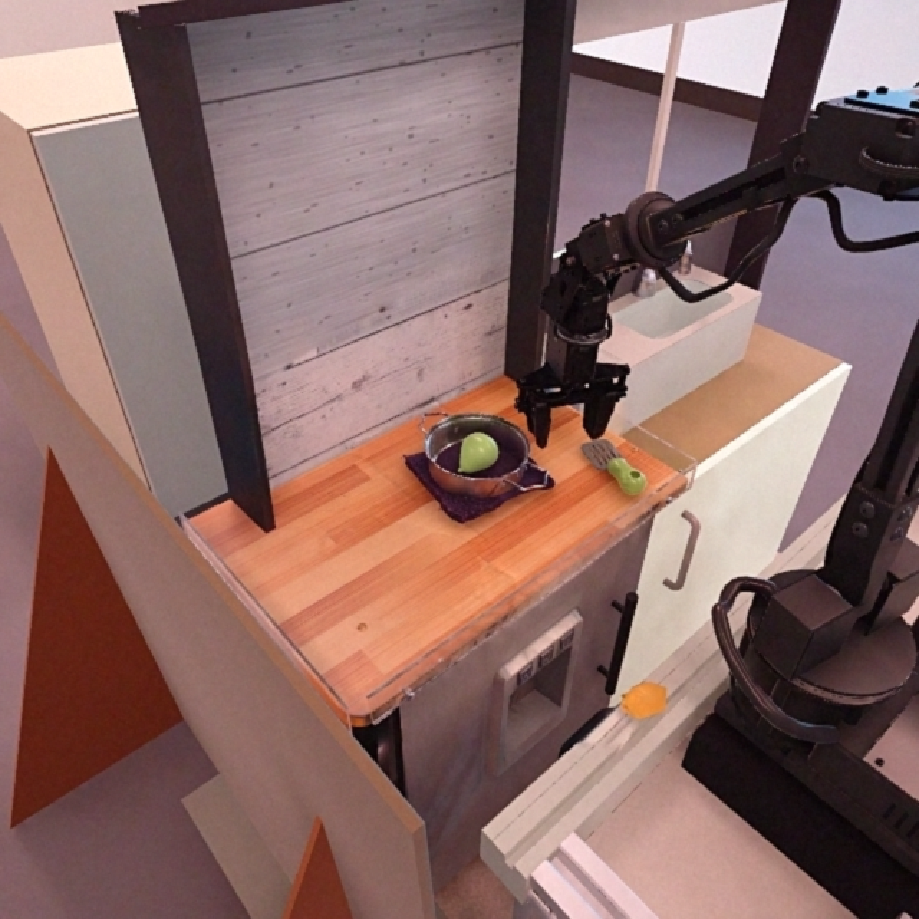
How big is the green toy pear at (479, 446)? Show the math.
Physical size ≈ 3.4 cm
Edges: (477, 470), (481, 433)
Size in pixels = √((481 - 477)² + (470 - 433)²) = 37 px
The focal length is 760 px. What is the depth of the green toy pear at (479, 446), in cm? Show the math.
Depth = focal length × physical size / size in pixels = 760 × 3.4 / 37 = 69.8 cm
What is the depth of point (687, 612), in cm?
107.5
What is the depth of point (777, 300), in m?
2.068
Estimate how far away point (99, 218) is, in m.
1.012
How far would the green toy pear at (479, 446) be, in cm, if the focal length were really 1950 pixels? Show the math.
Depth = focal length × physical size / size in pixels = 1950 × 3.4 / 37 = 179.2 cm
